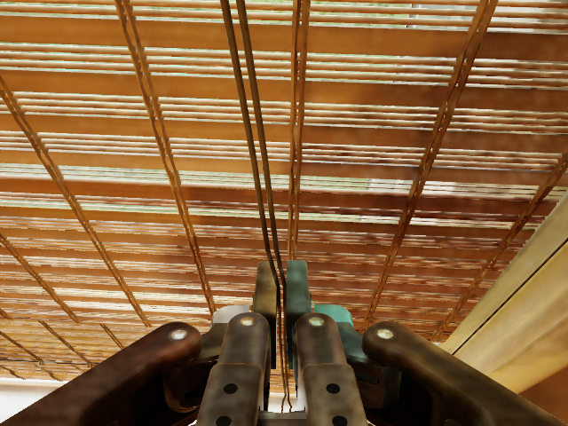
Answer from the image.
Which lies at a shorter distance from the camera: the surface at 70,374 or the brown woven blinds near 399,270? the brown woven blinds near 399,270
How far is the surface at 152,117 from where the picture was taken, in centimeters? approximately 15.9 cm
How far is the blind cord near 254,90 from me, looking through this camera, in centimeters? approximately 8.3 cm
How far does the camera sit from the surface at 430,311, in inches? approximately 10.9 in
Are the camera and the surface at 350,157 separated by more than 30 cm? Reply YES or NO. NO
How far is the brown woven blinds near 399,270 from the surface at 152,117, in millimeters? approximately 148 mm
